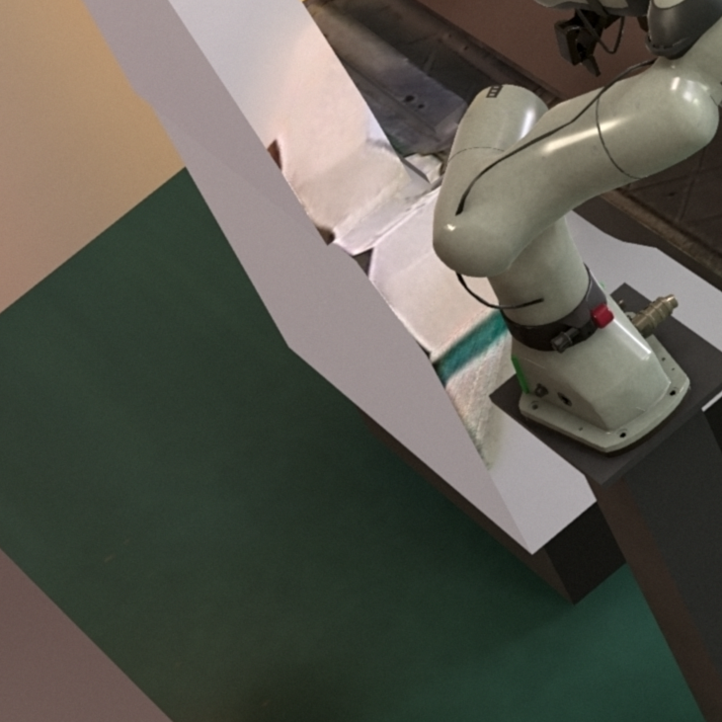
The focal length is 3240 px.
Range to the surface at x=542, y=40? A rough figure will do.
about 4.4 meters
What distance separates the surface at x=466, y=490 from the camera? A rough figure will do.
about 4.7 meters
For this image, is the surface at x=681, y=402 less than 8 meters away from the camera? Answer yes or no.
yes
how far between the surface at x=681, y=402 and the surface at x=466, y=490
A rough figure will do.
about 0.9 meters
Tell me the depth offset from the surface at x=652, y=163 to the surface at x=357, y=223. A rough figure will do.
about 0.8 meters
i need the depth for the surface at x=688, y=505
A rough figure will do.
about 4.0 meters
